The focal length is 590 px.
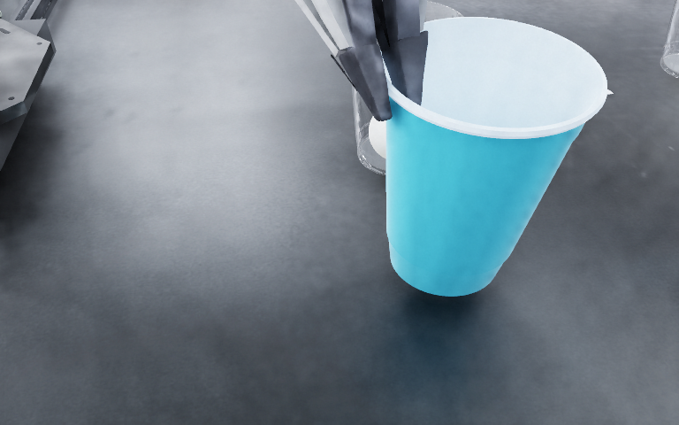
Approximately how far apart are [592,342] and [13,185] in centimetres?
36.5

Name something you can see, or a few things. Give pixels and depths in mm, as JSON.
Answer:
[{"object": "blue cup", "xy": [481, 204], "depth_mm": 242}]

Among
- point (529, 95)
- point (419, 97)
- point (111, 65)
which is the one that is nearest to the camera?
point (419, 97)

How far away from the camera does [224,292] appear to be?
12.69 inches

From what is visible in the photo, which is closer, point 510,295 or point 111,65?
point 510,295

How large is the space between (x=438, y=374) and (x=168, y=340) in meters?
0.135

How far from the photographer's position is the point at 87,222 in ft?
1.195

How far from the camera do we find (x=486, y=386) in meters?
0.279

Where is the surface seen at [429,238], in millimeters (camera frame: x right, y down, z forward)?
(40, 12, 266)

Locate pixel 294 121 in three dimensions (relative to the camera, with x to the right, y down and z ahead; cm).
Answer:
(-3.4, -6.9, 45.1)

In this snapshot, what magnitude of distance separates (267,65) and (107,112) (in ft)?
0.462

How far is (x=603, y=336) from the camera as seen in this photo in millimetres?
301

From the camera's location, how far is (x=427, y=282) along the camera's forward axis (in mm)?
294

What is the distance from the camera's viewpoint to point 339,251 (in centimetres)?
34.6

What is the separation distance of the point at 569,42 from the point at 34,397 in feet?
0.941

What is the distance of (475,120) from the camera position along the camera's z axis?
294 mm

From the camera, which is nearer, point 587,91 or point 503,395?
point 587,91

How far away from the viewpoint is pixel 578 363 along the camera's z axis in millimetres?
289
